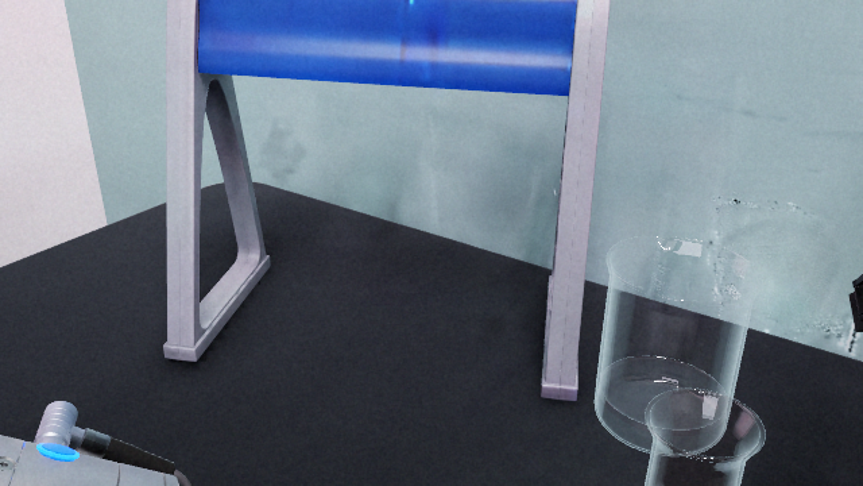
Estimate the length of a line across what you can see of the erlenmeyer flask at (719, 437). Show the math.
Physical size ≈ 4.2 cm
Endpoints: (652, 437), (765, 437)
Size in the image = 765 - 652 = 113 px
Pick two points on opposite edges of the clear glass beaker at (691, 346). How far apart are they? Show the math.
Physical size ≈ 8.5 cm
Endpoints: (601, 339), (742, 351)
Size in the image = √((742 - 601)² + (351 - 339)²) = 142 px
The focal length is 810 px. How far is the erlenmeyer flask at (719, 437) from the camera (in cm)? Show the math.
Distance from the camera = focal length · physical size / size in the image = 810 · 4.2 / 113 = 30.1 cm
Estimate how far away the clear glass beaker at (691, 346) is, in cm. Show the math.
Distance from the camera = focal length · physical size / size in the image = 810 · 8.5 / 142 = 48.5 cm
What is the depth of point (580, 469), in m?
0.51
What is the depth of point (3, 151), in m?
1.05
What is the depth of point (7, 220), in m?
1.08
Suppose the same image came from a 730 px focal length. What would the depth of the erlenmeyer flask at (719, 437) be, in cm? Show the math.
Distance from the camera = focal length · physical size / size in the image = 730 · 4.2 / 113 = 27.1 cm
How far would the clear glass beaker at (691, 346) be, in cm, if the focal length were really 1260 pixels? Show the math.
Distance from the camera = focal length · physical size / size in the image = 1260 · 8.5 / 142 = 75.4 cm
